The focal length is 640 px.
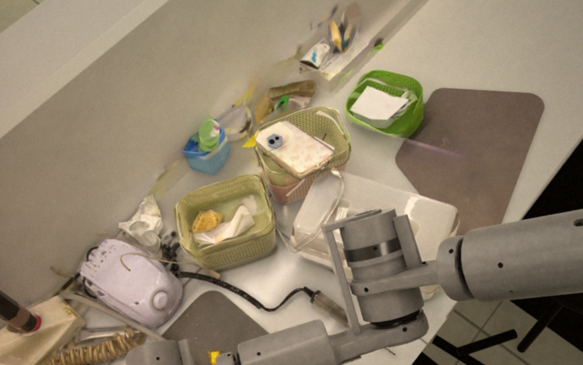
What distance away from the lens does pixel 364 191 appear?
108.1cm

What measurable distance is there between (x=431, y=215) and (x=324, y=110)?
0.279 meters

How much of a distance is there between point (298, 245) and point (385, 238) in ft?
1.398

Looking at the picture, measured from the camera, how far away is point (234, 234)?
113.2cm

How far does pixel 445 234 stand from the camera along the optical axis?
103.5 cm

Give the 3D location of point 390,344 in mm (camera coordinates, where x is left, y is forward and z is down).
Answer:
(-105, 682, 172)

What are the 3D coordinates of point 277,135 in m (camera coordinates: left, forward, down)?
(0.024, 1.110, -0.080)

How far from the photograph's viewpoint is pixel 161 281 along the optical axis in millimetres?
1099

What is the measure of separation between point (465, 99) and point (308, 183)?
0.388 m

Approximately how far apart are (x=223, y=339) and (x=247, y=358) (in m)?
0.443

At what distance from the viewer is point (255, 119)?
1.296 meters

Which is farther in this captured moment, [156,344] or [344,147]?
[344,147]

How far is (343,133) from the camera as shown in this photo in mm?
1157

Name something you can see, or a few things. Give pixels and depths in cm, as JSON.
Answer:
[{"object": "beige coiled cord", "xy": [78, 353], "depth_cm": 109.6}]

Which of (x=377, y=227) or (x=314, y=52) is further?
(x=314, y=52)

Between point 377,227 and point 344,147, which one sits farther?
point 344,147

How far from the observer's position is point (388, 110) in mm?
1241

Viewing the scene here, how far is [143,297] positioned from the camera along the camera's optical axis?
3.518 feet
